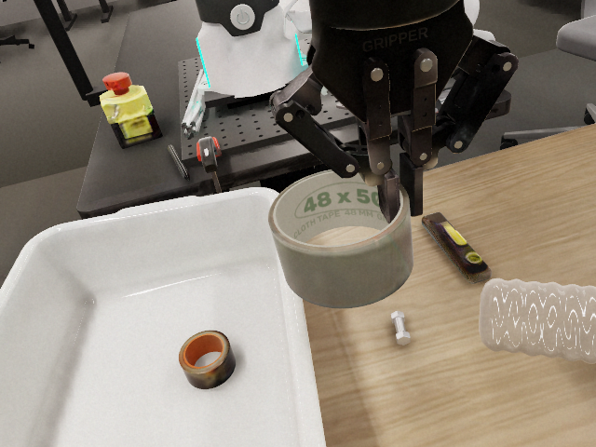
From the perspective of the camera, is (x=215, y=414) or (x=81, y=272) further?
(x=81, y=272)

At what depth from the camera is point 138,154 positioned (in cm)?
74.6

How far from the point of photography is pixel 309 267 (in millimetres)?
288

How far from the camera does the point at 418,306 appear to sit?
0.482 meters

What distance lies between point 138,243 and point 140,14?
4.075 ft

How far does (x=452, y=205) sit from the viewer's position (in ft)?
1.968

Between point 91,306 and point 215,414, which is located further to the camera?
point 91,306

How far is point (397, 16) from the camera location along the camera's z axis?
0.684ft

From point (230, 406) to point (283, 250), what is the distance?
7.71 inches

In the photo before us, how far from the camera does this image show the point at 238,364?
45.8 centimetres

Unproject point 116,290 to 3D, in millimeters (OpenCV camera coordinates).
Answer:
(-204, 75, 560)

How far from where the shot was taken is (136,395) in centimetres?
44.9

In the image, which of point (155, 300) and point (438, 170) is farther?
point (438, 170)

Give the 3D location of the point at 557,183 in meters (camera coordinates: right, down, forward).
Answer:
(0.314, -0.048, 0.600)

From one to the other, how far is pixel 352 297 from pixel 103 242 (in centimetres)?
33.4

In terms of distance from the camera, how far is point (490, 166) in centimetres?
65.3

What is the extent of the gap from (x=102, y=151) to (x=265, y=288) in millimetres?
406
